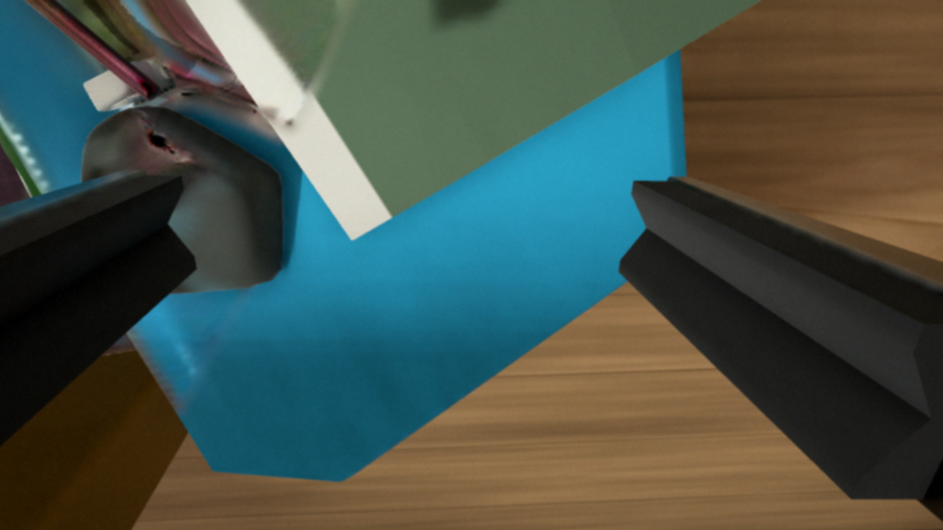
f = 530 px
L/R offset from the jaws to the spot at x=499, y=255: 3 centimetres right
gripper lateral delta to the spot at x=108, y=80: 9 centimetres left
gripper lateral delta to the spot at x=504, y=277: 3 centimetres right
